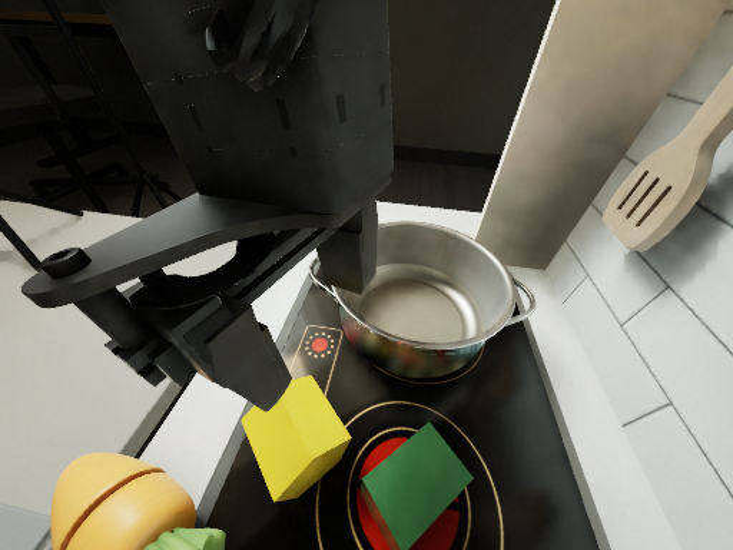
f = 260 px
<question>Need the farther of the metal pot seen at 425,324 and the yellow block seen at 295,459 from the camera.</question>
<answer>the metal pot</answer>
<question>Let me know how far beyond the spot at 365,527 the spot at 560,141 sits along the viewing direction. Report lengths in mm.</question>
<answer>~68 millimetres</answer>
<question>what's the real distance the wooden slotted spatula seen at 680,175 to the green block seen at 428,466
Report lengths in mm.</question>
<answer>~179 millimetres</answer>
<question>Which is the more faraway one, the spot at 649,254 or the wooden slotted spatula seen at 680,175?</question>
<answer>the spot at 649,254</answer>
